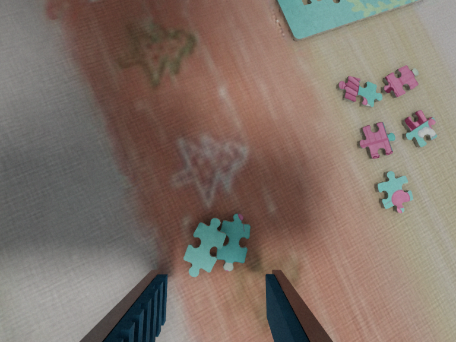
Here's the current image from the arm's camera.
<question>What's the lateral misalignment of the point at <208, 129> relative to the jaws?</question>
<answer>left: 0.006 metres</answer>
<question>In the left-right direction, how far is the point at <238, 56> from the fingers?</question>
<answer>right: 0.011 metres</answer>
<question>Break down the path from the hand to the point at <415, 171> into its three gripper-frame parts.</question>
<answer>right: 0.122 metres, then up: 0.051 metres, then forward: 0.029 metres</answer>
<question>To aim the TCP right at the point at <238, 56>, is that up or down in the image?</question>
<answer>up</answer>
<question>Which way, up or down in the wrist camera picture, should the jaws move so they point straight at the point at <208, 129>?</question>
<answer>up</answer>
